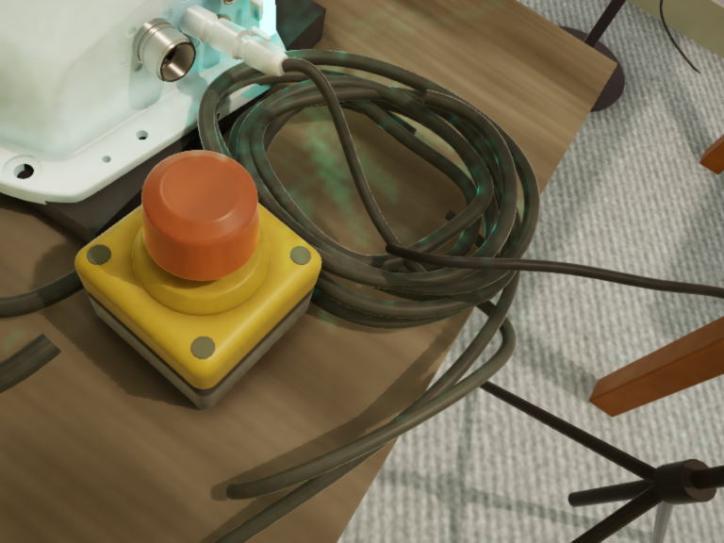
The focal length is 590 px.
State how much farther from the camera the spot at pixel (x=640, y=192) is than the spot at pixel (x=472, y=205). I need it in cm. 86.2
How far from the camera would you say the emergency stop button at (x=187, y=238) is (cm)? 19.4
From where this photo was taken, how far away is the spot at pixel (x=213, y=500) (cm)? 25.4
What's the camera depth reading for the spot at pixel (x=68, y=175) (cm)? 28.2
